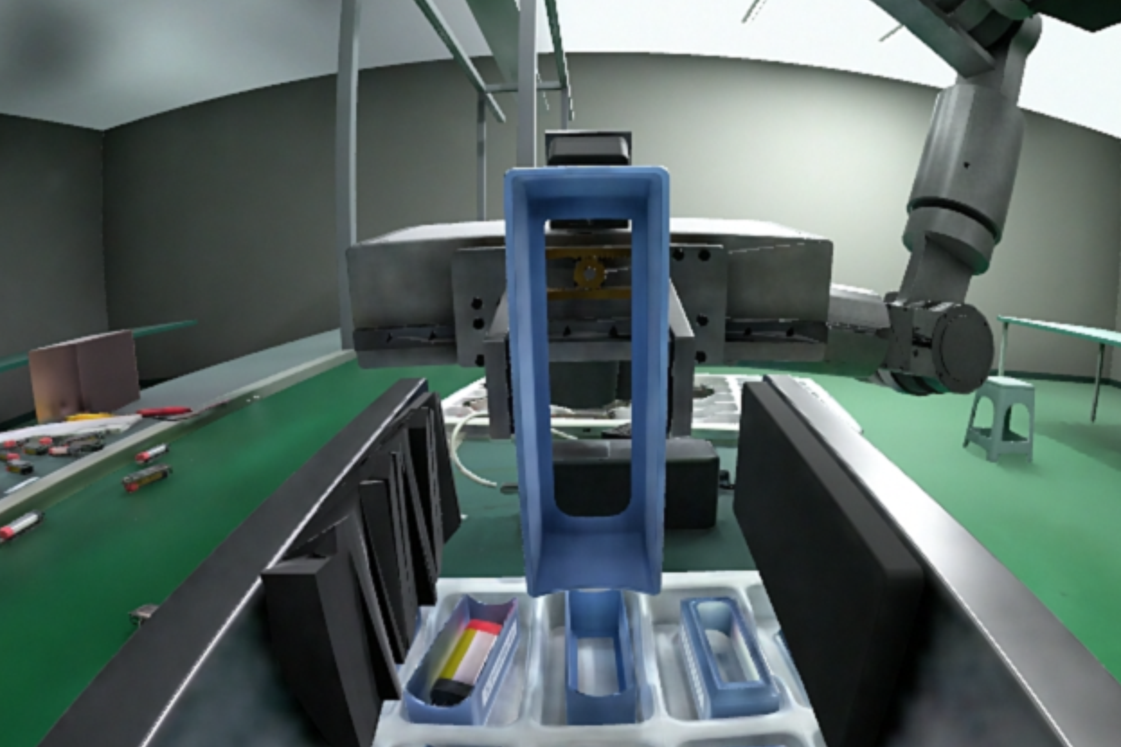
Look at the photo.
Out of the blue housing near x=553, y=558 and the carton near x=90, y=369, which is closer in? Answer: The blue housing.
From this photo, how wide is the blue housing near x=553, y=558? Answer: 1.0 in.
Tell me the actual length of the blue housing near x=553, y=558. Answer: 3.3 in.
